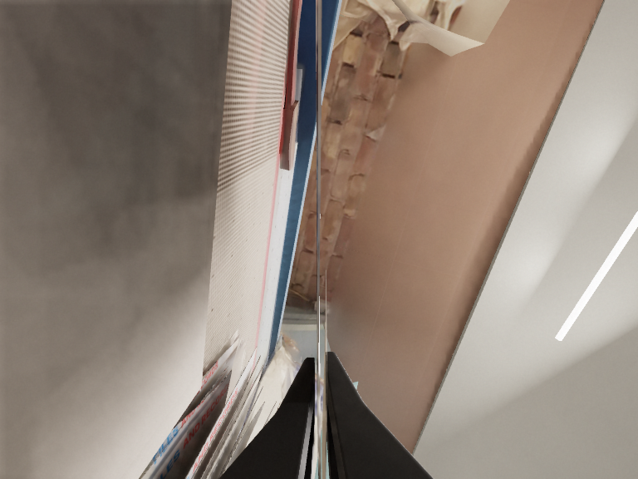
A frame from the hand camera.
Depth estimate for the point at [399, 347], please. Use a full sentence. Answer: The distance from the camera to the point at [399, 347] is 183.0 centimeters.
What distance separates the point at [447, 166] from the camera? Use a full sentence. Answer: In camera coordinates, the point at [447, 166] has a depth of 146.1 centimeters.
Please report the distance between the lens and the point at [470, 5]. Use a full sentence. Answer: The distance from the camera to the point at [470, 5] is 83.8 centimeters.
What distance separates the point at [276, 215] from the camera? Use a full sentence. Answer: The point at [276, 215] is at a depth of 61.1 centimeters.
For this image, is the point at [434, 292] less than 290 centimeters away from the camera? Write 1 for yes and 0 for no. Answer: 1
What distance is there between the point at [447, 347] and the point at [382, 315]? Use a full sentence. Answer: In the real scene, the point at [447, 347] and the point at [382, 315] are separated by 41.1 centimeters, point to point.
